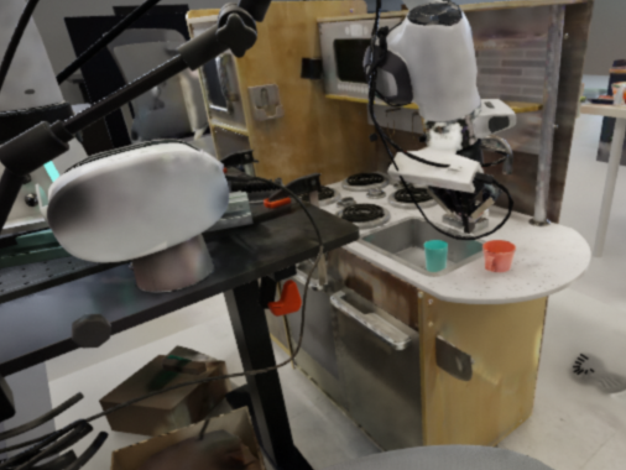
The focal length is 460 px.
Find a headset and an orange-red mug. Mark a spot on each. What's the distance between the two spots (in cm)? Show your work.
Headset: at (183, 179), depth ≈ 50.1 cm
Orange-red mug: at (496, 256), depth ≈ 79.5 cm
Gap in the image plane ≈ 41.9 cm
Depth gap = 79.5 - 50.1 = 29.4 cm
Total distance = √(gap in the image plane² + depth gap²) = √(41.9² + 29.4²) = 51.2 cm
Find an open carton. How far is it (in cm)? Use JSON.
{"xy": [238, 417], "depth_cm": 87.1}
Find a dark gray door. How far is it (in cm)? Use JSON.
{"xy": [391, 395], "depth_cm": 102.1}
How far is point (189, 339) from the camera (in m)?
1.65
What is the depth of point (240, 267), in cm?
58.9
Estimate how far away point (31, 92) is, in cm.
57.7
